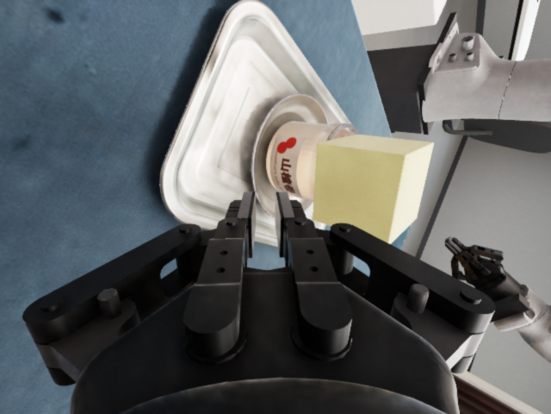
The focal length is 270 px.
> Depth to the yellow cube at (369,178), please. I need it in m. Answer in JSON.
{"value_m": 0.197}
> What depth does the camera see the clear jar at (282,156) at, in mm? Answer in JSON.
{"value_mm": 256}
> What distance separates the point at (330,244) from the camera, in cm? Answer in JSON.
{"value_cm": 11.1}
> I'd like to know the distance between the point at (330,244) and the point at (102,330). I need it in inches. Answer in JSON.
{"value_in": 3.2}
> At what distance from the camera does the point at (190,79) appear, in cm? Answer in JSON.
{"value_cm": 20.1}
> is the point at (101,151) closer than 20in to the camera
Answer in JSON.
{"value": true}
